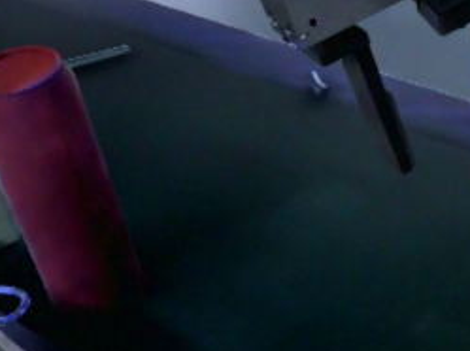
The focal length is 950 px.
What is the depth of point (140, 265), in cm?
60.9
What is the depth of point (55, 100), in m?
0.488
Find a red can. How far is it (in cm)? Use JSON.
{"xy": [63, 233], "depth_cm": 53.0}
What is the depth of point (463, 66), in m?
2.123
